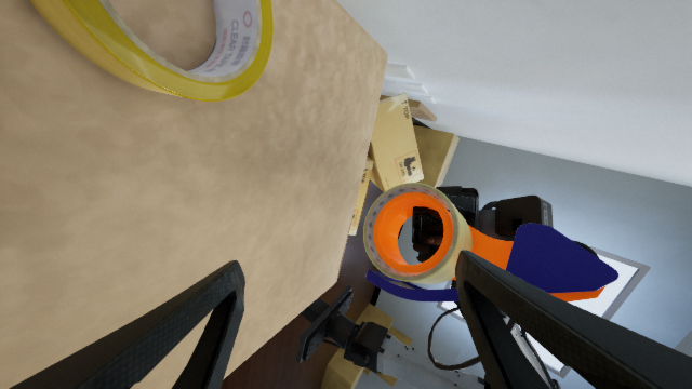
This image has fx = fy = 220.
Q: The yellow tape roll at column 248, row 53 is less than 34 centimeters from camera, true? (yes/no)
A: Yes
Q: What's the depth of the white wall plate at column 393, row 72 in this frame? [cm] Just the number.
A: 60.0
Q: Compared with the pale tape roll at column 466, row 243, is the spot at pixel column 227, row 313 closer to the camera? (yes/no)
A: Yes
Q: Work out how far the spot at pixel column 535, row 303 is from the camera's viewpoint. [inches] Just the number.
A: 2.3
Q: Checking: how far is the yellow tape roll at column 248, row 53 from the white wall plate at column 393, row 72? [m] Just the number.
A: 0.548
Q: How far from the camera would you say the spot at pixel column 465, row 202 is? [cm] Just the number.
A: 24.4
